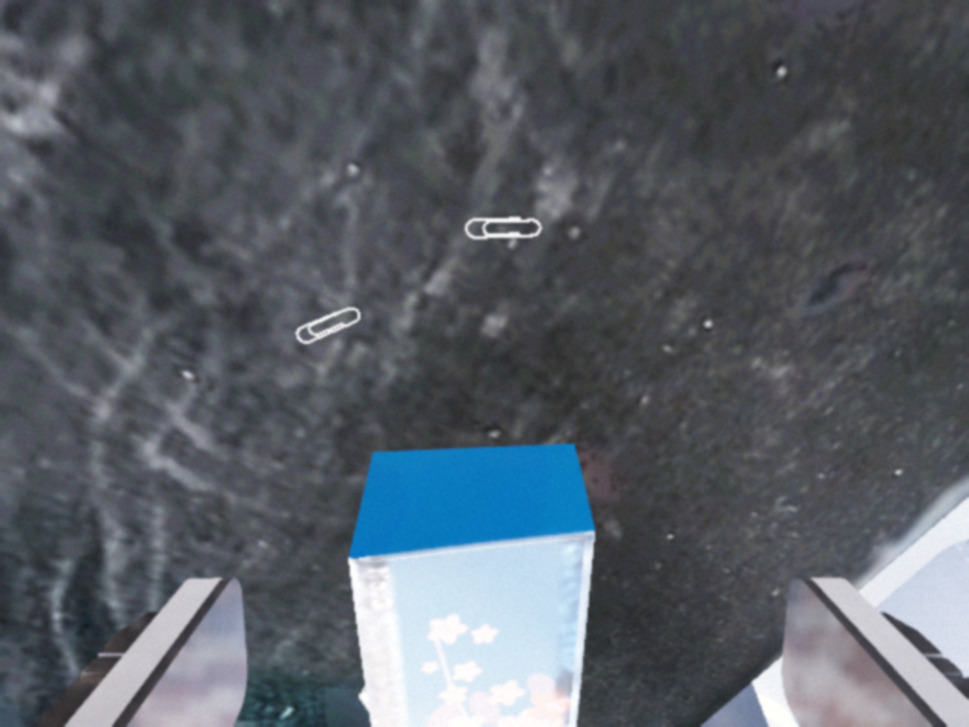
Would the gripper have to move left or right to meet the spot at pixel column 274, row 237? Reply in plain English. I'm going with left.
With depth held fixed, what translation aligns the gripper with the long blue box located at column 495, row 620? Reply in plain English. About 0.1 in left and 0.8 in down.
How far in front of the end effector tip, along its axis, is the spot at pixel column 898, row 49? Reply in plain English. Approximately 5.6 in.
Can you tell me how I should move the hand, sideways, vertically and forward or back, to get to the spot at pixel column 323, row 340? Reply in plain English. Move 2.7 in left, 0.7 in up and 6.8 in forward.
How far left/right must the TCP travel to sit in line with the spot at pixel column 898, row 49? Reply in plain English. 5.2 in right or so.
